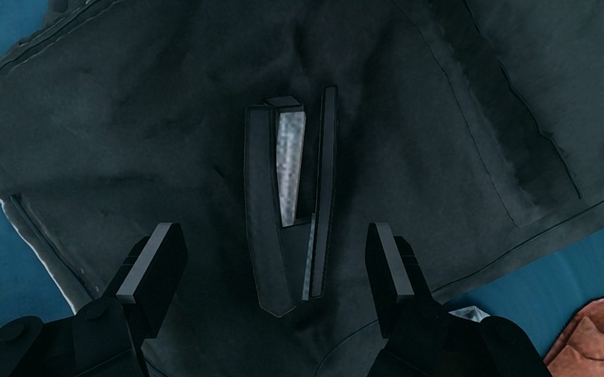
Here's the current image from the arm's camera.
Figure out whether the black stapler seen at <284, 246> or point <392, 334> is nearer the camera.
point <392, 334>
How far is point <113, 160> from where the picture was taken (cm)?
19.9
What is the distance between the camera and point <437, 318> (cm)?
8.8
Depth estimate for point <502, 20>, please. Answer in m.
0.162
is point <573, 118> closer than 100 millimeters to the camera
No
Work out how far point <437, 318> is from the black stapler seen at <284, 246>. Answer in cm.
10.5
